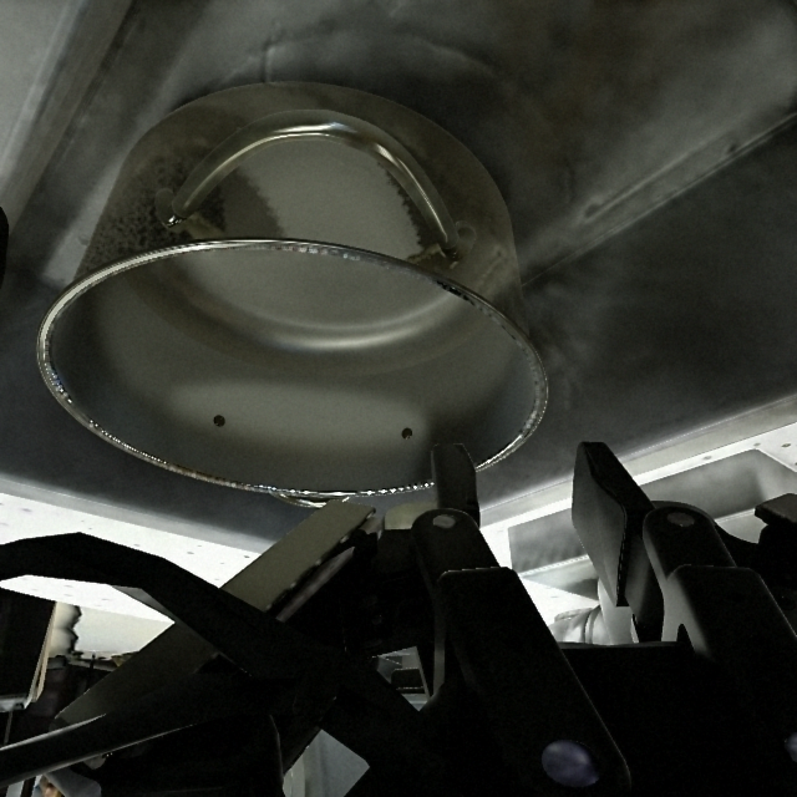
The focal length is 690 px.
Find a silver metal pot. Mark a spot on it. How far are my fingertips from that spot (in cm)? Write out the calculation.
Where the fingertips would meet: at (518, 476), depth ≈ 17.1 cm
Silver metal pot: at (192, 335), depth ≈ 23.9 cm
Ahead = object depth - fingertip depth = 23.9 - 17.1 = 6.8 cm
Right of the fingertips ≈ -10.1 cm
Down from the fingertips ≈ -4.1 cm
Straight-line distance = sqrt(ahead^2 + right^2 + down^2) = sqrt(6.8^2 + (-10.1)^2 + (-4.1)^2) = 12.8 cm
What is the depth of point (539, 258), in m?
0.223
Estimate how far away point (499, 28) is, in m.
0.156
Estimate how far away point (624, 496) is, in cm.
13.8
